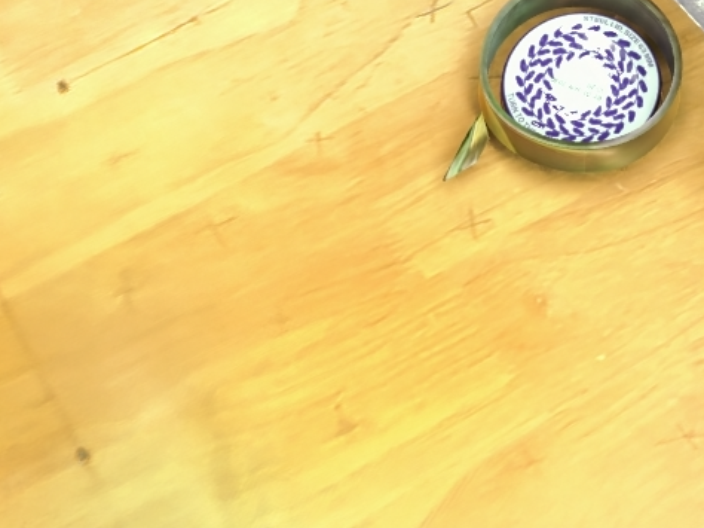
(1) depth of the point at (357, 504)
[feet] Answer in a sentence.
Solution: Measured from the camera, the point at (357, 504) is 4 ft away.
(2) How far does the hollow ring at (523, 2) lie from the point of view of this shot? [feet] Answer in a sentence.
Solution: Judging by eye, the hollow ring at (523, 2) is 4 ft from the camera.
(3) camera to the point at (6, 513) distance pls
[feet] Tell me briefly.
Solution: The depth at the point at (6, 513) is 4 ft.
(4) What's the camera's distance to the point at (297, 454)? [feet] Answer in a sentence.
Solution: The photo places the point at (297, 454) at a depth of 4 ft.
